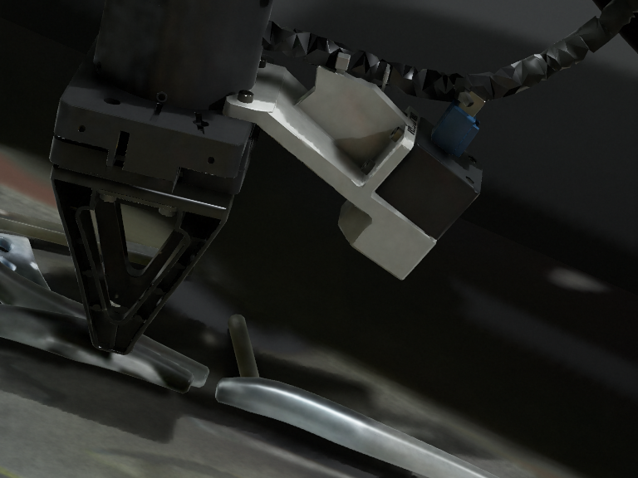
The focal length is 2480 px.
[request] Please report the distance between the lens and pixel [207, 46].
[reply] 84.2 centimetres
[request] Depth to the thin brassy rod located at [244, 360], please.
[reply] 94.1 centimetres
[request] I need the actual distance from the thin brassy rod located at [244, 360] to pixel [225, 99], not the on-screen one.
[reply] 12.7 centimetres
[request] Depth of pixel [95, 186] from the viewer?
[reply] 85.1 centimetres
